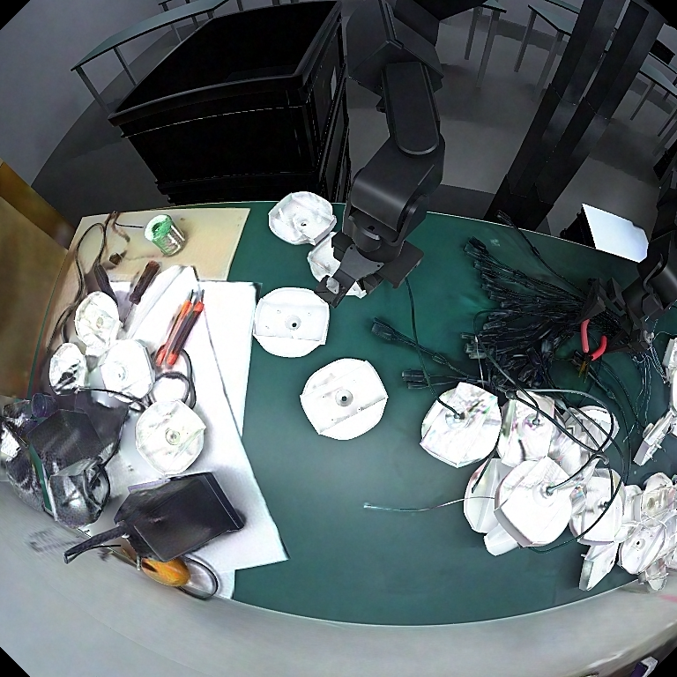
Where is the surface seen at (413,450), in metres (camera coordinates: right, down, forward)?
(0.108, 0.161, 0.423)

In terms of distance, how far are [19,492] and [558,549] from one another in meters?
1.10

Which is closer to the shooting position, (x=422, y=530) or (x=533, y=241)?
(x=422, y=530)

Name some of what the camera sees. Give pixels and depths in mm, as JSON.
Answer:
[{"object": "dark red screwdriver", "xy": [145, 278], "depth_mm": 501}, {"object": "plastic housing", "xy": [367, 382], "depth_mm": 439}, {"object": "black box", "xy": [163, 512], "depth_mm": 337}]

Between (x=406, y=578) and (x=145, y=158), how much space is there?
94.2 cm

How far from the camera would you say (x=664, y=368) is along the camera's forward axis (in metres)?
0.41

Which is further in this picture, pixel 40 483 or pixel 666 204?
pixel 40 483

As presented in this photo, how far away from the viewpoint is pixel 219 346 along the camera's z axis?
480 millimetres

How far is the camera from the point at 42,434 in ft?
1.23

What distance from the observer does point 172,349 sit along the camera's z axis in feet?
1.53

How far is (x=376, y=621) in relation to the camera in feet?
1.14

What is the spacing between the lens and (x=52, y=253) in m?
0.54

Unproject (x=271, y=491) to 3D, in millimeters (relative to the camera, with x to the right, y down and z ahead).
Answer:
(-99, 224, 418)

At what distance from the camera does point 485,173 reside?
4.792 ft

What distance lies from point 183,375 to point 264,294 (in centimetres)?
18.6

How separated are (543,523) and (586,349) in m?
0.32

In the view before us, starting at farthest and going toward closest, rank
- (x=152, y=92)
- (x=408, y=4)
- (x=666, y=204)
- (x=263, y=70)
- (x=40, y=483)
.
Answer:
(x=263, y=70) → (x=152, y=92) → (x=40, y=483) → (x=666, y=204) → (x=408, y=4)

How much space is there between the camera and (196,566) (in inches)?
14.94
